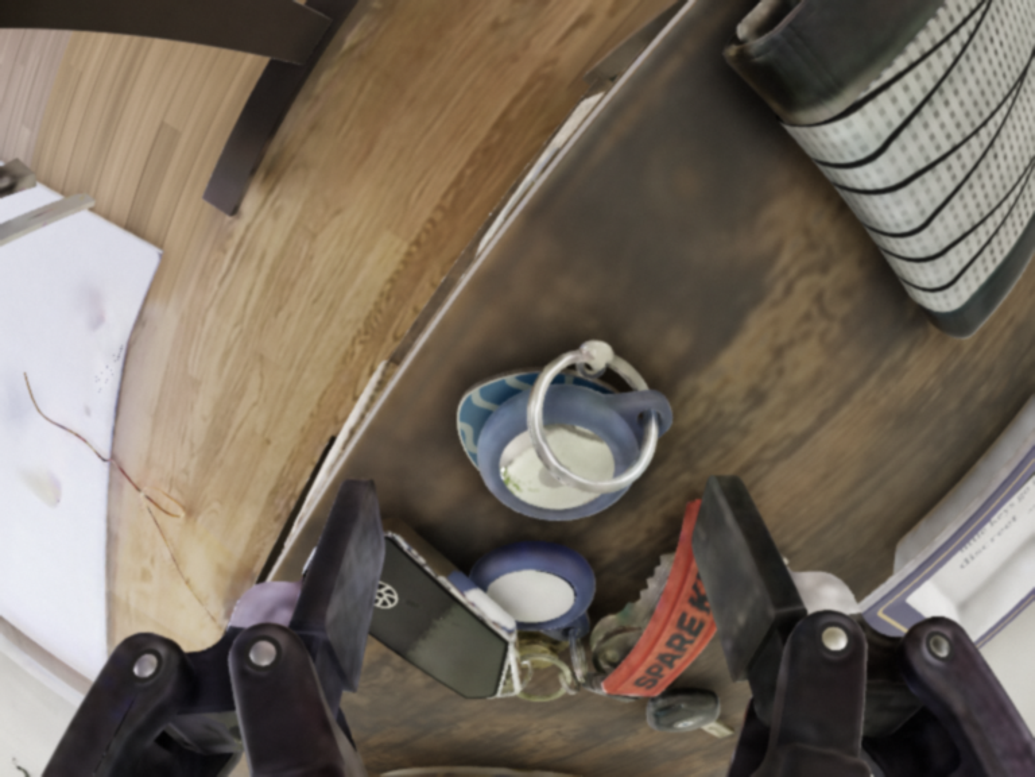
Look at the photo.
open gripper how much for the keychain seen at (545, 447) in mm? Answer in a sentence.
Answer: I'd say 44 mm.
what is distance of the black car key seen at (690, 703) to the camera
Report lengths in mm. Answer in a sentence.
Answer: I'd say 171 mm.
